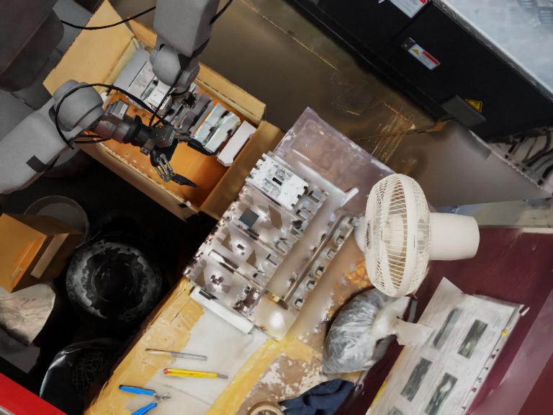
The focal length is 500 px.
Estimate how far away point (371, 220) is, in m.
1.087
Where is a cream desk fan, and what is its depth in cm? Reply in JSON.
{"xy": [456, 237], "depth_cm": 105.0}
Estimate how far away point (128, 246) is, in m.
1.867
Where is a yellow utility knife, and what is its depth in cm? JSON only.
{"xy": [170, 370], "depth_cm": 123.1}
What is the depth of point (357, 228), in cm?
131.1
